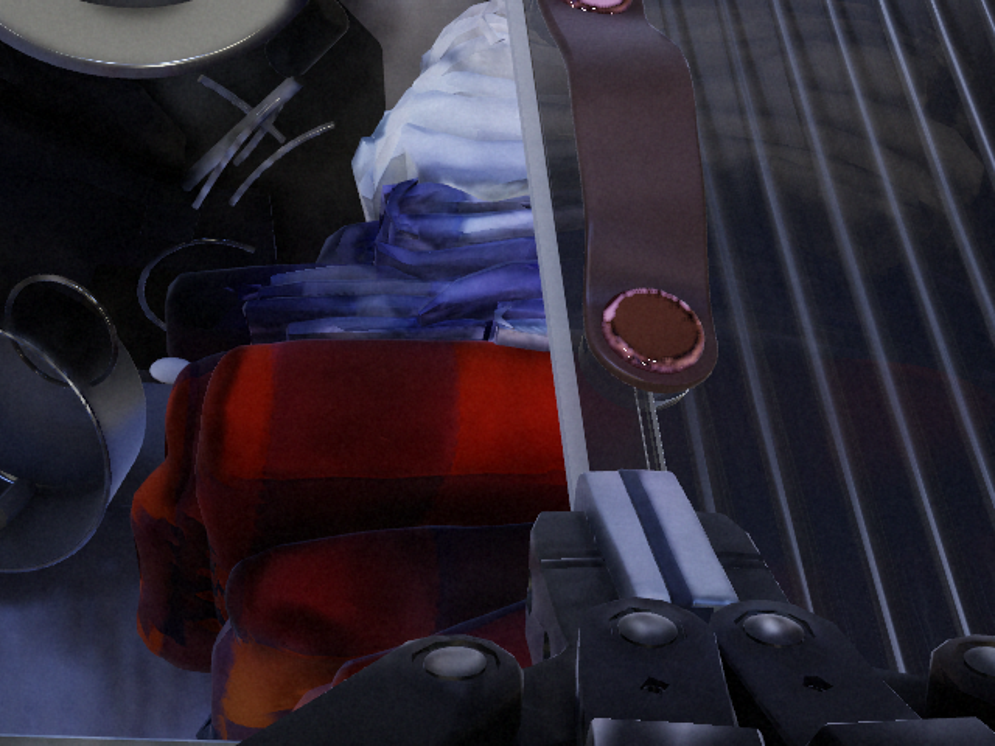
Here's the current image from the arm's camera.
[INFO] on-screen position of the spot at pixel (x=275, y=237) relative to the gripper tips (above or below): above
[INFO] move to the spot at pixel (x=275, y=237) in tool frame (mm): left by 52; down by 22; forward by 290
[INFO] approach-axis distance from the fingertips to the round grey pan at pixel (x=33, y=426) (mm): 270
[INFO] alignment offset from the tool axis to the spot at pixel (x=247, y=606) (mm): left by 55; down by 78
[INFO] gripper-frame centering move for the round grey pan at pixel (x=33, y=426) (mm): left by 130; down by 79
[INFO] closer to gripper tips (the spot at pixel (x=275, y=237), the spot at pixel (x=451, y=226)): spot at pixel (x=451, y=226)
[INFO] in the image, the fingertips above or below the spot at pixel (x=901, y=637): above
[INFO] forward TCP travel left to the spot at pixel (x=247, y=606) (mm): 139
